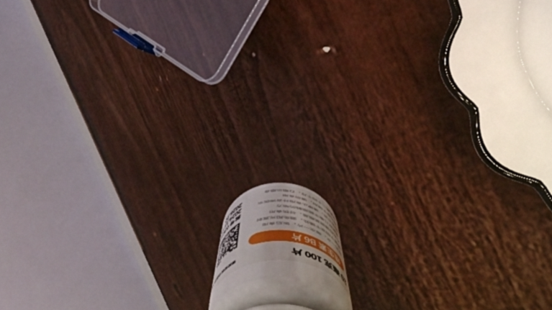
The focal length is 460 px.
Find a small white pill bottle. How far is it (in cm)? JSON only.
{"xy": [304, 276], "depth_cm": 9.4}
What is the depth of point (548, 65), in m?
0.18
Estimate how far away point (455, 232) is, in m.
0.23
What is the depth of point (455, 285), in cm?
24.2
